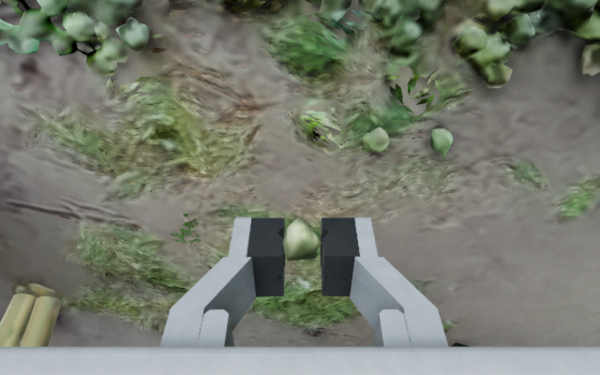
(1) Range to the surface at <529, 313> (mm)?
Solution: 315 mm.
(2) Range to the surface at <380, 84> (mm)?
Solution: 196 mm.
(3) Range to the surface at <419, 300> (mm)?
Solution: 98 mm.
